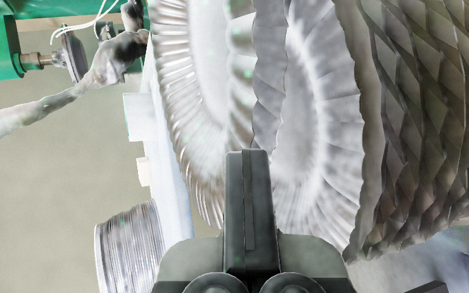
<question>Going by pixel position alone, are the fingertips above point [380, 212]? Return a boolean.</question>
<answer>True.</answer>
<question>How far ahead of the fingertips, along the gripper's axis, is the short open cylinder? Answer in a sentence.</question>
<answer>It's 34.6 cm.</answer>
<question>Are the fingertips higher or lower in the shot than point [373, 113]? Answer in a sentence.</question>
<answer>In the shot, the fingertips appear lower than point [373, 113].</answer>
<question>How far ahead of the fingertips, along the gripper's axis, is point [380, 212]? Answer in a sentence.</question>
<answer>It's 2.4 cm.</answer>
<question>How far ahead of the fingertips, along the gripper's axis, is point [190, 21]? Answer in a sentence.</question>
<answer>It's 16.6 cm.</answer>
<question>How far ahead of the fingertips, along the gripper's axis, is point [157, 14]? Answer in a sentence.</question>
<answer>It's 18.8 cm.</answer>
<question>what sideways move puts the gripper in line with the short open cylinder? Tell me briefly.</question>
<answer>Best guess: 14.2 cm to the left.</answer>
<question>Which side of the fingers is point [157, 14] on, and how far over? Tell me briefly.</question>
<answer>Probably 6.4 cm to the left.</answer>
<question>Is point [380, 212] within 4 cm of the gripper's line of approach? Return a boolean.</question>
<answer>false</answer>
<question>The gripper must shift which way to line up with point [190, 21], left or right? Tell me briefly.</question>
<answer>Going by the photo, left.</answer>
